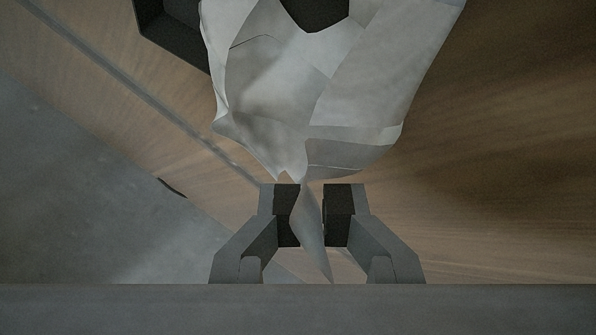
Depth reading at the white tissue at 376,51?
Maybe 8.6 centimeters.
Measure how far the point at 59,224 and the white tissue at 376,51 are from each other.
Straight line: 47.0 centimeters.
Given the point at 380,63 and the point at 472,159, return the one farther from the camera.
The more distant is the point at 472,159.
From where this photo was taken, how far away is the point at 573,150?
Looks like 13.7 centimeters.
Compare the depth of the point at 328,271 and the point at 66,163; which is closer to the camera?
The point at 328,271, I think.
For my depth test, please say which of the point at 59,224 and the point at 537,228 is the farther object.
The point at 59,224 is deeper.
